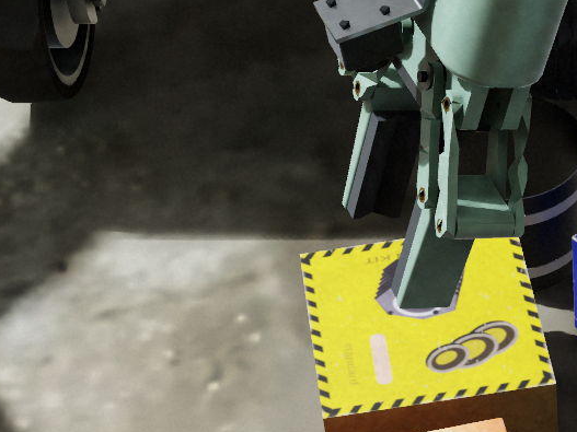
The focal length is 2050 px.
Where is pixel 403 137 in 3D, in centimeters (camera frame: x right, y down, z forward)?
(4.7, -3.2, 84.1)

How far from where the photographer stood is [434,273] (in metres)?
0.80

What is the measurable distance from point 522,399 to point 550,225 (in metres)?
0.15

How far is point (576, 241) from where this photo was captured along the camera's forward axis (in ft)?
3.74

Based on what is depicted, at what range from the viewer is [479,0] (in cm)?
72.5

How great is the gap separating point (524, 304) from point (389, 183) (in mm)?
268

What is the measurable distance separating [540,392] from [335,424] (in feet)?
0.35

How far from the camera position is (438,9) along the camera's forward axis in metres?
0.75

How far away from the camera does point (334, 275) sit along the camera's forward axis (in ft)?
3.72

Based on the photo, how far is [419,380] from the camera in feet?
3.51

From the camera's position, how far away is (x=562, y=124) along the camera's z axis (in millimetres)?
1224

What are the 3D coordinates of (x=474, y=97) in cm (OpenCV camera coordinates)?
(6.8, -4.3, 74.8)

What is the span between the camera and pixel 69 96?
1.35m

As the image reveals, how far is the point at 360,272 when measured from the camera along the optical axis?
113.2 cm

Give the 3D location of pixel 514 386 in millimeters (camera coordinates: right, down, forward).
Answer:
(117, 88, 1060)
